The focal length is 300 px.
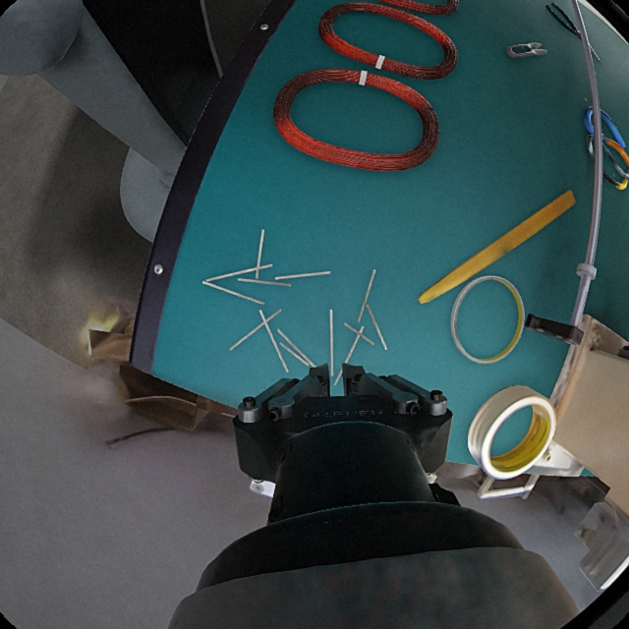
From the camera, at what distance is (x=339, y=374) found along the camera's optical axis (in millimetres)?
252

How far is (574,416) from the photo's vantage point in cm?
22.4

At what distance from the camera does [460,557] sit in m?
0.024

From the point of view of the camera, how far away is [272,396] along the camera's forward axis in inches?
5.06

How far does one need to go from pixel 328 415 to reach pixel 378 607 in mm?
101

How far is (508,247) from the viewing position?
233mm

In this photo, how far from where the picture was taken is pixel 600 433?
0.592 ft

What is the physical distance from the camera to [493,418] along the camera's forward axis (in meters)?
0.229

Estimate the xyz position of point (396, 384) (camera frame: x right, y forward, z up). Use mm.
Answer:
(40, 139, -34)

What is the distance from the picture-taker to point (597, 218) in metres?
0.180

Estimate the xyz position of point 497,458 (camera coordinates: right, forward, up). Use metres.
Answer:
(0.202, 0.259, -0.159)

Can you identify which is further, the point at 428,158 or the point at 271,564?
the point at 428,158

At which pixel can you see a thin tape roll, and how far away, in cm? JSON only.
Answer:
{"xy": [521, 311], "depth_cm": 23.8}

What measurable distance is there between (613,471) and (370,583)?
31.6 cm

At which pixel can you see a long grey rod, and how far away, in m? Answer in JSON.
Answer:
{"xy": [571, 335], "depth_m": 0.189}

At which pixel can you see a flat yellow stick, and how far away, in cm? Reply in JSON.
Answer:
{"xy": [482, 263], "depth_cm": 23.6}

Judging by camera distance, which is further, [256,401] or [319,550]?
[256,401]

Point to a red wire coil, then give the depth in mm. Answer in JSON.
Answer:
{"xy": [415, 155], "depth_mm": 218}

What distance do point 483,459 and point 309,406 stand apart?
21.4cm

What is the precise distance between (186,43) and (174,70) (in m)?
0.044

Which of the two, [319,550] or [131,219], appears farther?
[131,219]
